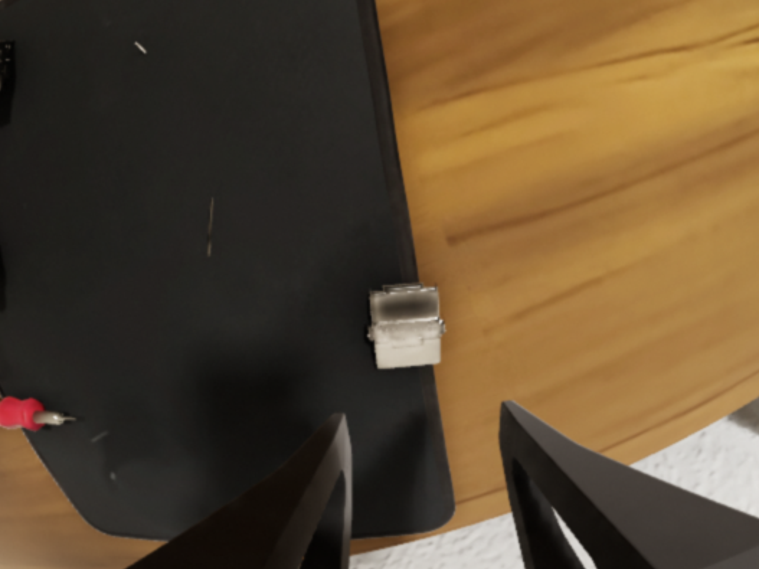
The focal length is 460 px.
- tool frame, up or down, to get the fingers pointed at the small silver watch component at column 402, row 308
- Up
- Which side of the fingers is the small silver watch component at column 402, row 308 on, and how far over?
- Left 0.4 centimeters
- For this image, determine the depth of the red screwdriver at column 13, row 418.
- Approximately 14.9 centimeters
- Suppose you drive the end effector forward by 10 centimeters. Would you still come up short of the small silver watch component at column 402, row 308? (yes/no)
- No
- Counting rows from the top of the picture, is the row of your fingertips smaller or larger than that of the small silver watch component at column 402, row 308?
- Larger
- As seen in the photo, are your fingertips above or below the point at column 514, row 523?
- Above
